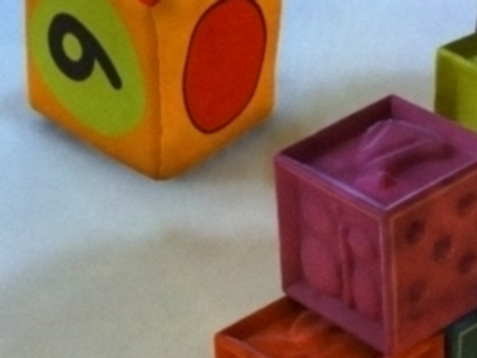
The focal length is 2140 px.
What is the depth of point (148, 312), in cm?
79.7
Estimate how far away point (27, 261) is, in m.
0.83
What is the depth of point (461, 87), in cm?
71.0
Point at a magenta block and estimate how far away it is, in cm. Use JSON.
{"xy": [395, 239], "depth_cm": 65.4}
